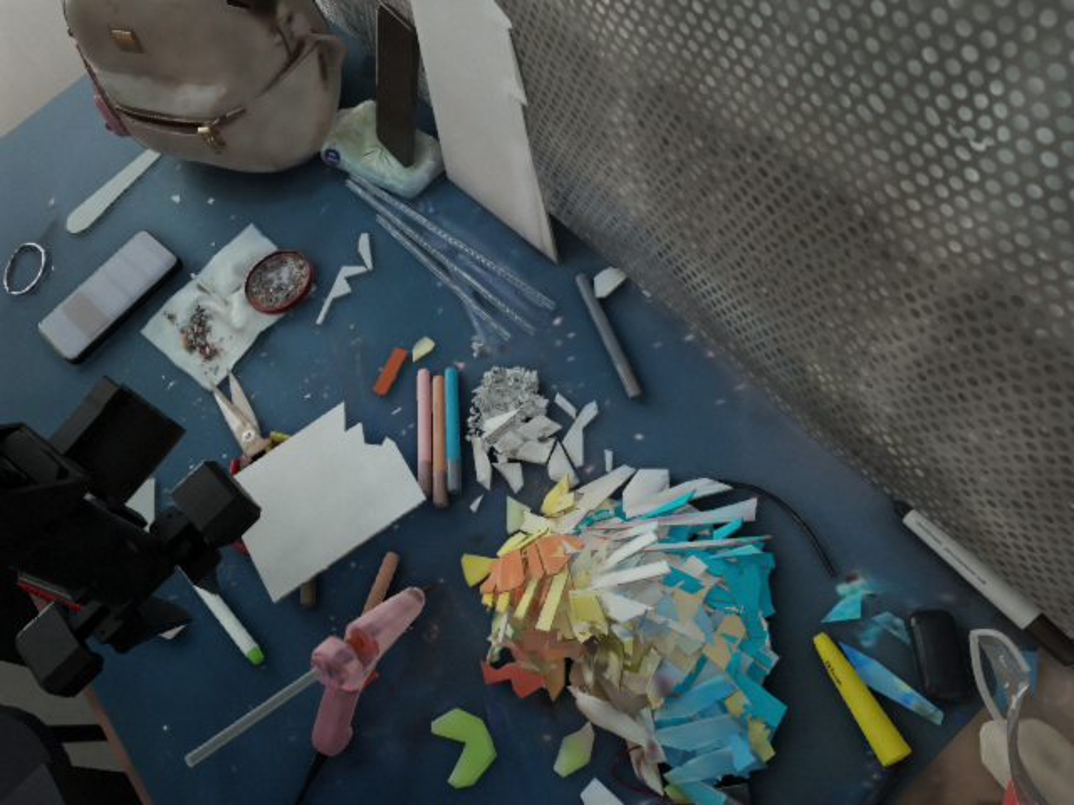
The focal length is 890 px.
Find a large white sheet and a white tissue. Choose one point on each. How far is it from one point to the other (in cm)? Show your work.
Large white sheet: pixel (346, 482), depth ≈ 75.5 cm
White tissue: pixel (200, 344), depth ≈ 89.3 cm
Offset across the image ≈ 21.6 cm
Depth offset = 89.3 - 75.5 = 13.8 cm
Distance = sqrt(offset across the image^2 + depth offset^2) = sqrt(21.6^2 + 13.8^2) = 25.6 cm
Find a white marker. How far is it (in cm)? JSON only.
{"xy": [218, 606], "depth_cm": 75.2}
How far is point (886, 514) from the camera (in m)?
0.670
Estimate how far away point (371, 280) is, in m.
0.886
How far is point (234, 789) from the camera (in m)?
0.692
